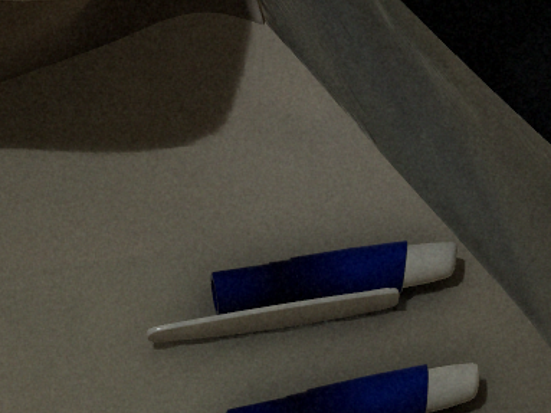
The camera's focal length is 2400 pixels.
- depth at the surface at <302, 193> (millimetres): 491
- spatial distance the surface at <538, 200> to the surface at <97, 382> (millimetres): 96
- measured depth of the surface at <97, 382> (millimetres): 462
